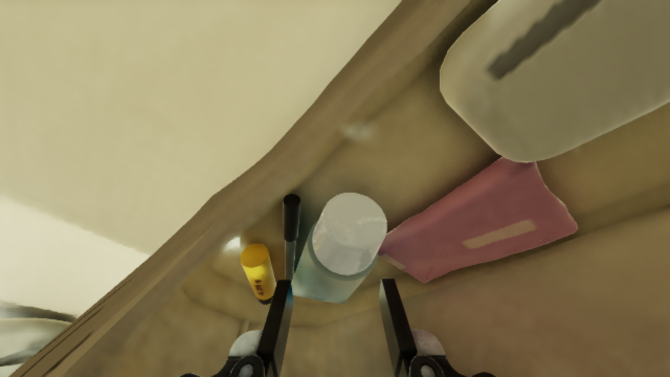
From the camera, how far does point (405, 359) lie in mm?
81

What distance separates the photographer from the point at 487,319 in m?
0.112

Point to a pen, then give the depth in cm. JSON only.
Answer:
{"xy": [293, 203], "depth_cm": 9.0}

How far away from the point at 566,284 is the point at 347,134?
0.426 ft

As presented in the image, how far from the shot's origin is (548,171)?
81mm

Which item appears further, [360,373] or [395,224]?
[360,373]

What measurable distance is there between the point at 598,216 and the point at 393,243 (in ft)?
0.318

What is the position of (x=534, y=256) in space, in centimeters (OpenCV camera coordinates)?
(10.7, 3.6, 10.8)

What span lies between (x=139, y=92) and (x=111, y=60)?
0.010m

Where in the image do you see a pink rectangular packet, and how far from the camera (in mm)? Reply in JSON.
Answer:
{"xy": [484, 205], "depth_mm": 80}

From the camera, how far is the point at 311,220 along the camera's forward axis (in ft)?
0.357

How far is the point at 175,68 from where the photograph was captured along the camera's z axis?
6.5 cm

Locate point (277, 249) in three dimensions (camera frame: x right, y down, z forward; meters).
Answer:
(-0.037, 0.040, 0.131)

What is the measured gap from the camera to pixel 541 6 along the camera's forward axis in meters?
0.035

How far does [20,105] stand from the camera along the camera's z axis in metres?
0.075

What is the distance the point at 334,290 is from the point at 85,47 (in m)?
0.123

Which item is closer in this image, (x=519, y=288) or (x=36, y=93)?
(x=36, y=93)

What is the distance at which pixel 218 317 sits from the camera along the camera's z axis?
0.532ft

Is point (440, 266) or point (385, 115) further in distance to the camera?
point (440, 266)
